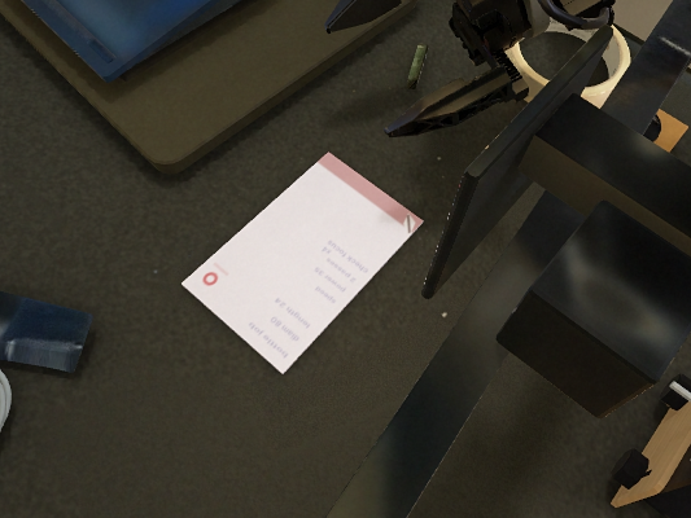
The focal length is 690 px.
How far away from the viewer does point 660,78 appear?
28.6cm

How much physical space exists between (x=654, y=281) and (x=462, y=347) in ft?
0.208

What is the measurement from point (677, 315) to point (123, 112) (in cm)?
38.7

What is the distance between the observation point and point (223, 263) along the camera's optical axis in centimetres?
43.8

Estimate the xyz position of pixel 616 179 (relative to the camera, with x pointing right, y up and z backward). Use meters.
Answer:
(0.082, 0.024, -0.206)

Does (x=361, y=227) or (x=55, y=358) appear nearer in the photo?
(x=55, y=358)

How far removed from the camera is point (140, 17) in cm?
47.4

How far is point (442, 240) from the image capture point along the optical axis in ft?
0.745

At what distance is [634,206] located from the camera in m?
0.204

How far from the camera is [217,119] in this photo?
1.537 feet

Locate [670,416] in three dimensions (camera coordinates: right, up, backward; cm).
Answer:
(19.0, -9.2, -39.7)

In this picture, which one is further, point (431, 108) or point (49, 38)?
point (49, 38)

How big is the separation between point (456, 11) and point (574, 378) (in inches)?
11.66

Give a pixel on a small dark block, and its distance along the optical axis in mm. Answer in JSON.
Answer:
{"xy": [16, 320], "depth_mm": 402}

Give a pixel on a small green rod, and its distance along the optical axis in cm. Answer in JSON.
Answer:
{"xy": [416, 64], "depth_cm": 51.2}

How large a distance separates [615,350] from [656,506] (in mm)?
249

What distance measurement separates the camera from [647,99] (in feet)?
0.919

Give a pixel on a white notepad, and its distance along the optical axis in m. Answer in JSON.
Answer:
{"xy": [272, 257], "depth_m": 0.441}

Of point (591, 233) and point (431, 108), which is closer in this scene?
point (591, 233)

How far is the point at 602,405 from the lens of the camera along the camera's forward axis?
208 millimetres
